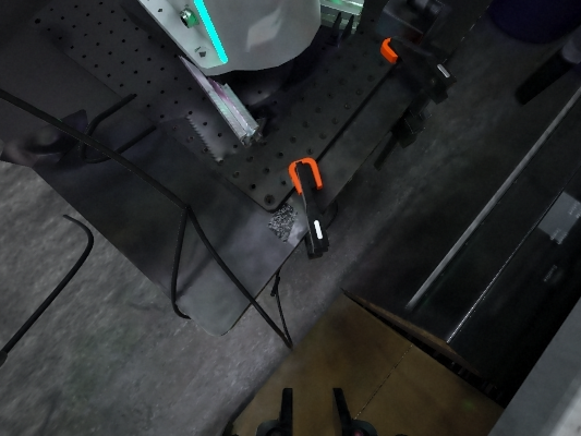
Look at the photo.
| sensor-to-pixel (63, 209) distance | 111 centimeters |
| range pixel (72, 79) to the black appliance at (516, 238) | 57 centimeters |
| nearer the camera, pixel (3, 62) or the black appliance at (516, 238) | The black appliance at (516, 238) |
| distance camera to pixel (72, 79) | 35 centimeters |
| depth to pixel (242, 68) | 26 centimeters |
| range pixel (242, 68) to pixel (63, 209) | 129 centimeters |
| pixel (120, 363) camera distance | 97 centimeters |
